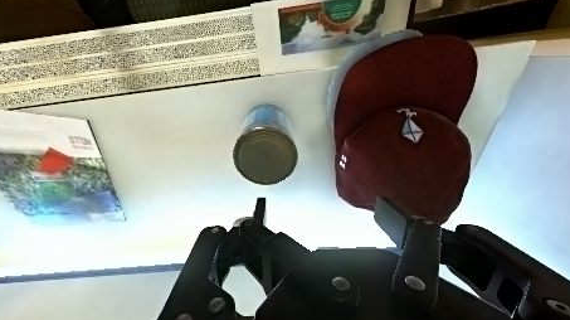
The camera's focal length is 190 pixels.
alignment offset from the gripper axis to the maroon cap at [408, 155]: Right by 4.9 inches, then up by 0.9 inches
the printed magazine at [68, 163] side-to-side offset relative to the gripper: Left by 16.0 inches
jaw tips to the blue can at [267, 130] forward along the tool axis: 2.2 inches
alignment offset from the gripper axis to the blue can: Left by 1.8 inches, then up by 2.1 inches
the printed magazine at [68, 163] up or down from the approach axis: Down
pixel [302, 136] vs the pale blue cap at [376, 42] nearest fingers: Pixel [302, 136]
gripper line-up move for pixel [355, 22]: Right by 4.6 inches, then up by 9.6 inches
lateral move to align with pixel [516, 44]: Right by 11.5 inches
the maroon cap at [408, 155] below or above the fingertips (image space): Above
